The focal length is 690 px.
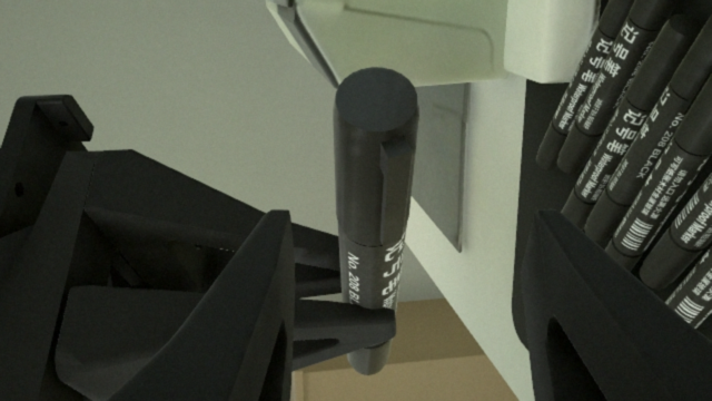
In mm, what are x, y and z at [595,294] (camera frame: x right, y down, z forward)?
(25, 10, 73)

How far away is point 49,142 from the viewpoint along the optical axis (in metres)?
0.193

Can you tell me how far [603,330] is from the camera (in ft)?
0.233

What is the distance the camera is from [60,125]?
0.196m

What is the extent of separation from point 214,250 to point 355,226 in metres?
0.092

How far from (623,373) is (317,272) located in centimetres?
13.4

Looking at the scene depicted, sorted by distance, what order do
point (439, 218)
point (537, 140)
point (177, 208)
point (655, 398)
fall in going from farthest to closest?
point (439, 218) → point (537, 140) → point (177, 208) → point (655, 398)

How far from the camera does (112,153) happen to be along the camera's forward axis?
175 millimetres

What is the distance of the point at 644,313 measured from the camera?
6.8cm

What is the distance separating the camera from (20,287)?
0.160m

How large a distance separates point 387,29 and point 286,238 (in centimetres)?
35.4

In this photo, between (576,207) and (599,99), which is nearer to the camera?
(599,99)

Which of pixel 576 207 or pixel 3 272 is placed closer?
pixel 3 272

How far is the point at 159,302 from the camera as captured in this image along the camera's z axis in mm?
158

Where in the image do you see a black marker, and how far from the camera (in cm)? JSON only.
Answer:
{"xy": [368, 116], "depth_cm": 11.0}

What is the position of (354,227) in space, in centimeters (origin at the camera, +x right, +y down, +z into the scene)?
(0.0, 0.5, 13.8)

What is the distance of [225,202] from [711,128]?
18.0 cm

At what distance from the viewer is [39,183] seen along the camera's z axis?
187 mm
